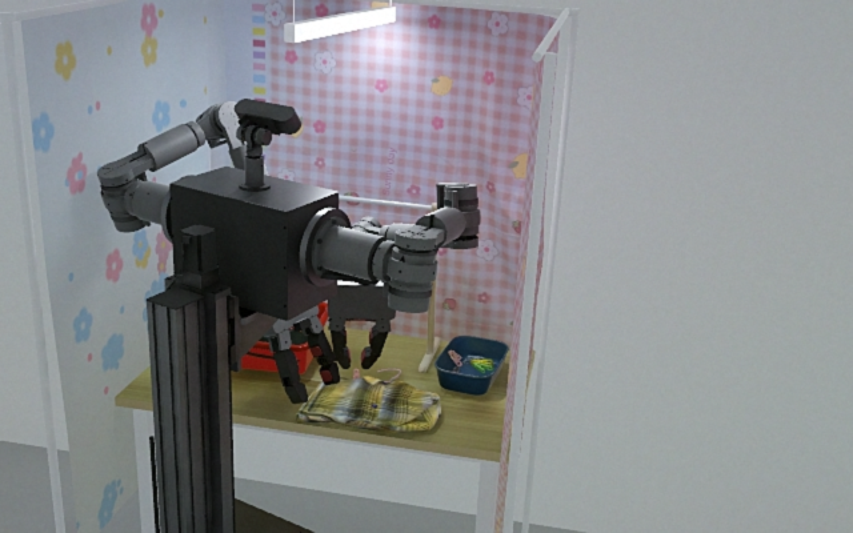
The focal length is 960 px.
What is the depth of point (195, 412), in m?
1.995
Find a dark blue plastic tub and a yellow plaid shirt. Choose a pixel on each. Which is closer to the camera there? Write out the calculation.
Dark blue plastic tub: pixel (493, 348), depth ≈ 276.9 cm
Yellow plaid shirt: pixel (369, 411), depth ≈ 243.6 cm
Depths: 243.6 < 276.9
Closer to the camera: yellow plaid shirt
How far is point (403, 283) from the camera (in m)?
1.882
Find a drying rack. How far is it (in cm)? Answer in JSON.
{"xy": [431, 333], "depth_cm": 276.4}
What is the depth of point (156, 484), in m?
2.134
